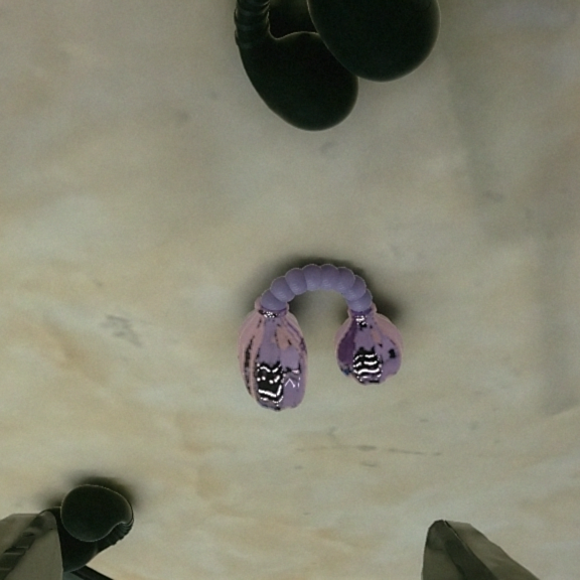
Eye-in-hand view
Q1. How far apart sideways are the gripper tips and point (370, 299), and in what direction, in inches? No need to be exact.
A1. Right 1 in

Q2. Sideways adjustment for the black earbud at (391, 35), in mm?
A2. Right 18 mm

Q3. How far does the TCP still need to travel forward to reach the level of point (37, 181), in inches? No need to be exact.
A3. 2 in

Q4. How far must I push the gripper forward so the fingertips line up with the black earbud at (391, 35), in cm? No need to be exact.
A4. 3 cm

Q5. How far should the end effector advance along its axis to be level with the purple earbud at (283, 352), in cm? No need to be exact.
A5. 4 cm

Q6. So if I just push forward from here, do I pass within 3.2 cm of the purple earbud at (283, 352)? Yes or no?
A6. Yes

